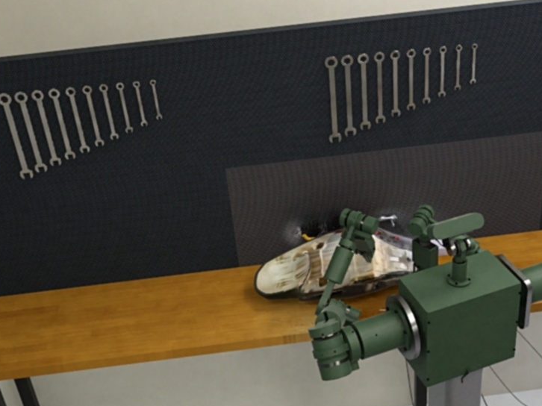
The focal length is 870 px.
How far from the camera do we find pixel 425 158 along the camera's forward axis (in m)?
3.203

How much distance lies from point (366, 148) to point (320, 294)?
55.8cm

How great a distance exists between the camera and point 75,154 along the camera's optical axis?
308.2 centimetres

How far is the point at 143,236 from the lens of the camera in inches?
129.52

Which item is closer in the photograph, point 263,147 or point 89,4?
point 89,4

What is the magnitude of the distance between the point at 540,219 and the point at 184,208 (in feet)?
4.583

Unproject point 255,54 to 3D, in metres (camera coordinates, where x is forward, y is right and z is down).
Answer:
(2.932, -0.051, -0.496)

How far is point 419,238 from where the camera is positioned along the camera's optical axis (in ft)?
9.910

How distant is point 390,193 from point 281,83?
625mm

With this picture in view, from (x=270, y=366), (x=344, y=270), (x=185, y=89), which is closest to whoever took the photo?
(x=344, y=270)

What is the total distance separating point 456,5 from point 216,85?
85.5 centimetres

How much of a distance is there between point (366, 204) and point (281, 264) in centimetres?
39.8

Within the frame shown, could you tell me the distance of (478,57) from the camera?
299.9 cm

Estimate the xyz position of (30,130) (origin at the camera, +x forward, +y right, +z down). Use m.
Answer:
(3.007, -0.819, -0.248)

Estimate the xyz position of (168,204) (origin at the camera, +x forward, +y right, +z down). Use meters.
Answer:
(3.224, -0.378, 0.007)

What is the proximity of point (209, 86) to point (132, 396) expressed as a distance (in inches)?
60.18

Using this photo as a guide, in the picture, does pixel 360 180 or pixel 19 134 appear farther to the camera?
pixel 360 180

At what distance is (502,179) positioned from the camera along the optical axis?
3.279 meters

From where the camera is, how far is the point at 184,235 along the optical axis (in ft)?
10.835

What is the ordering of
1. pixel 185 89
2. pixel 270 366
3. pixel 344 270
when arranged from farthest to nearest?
1. pixel 270 366
2. pixel 185 89
3. pixel 344 270

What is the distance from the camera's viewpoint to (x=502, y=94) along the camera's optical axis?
3.084 meters

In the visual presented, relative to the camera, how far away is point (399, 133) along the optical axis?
313.6 cm
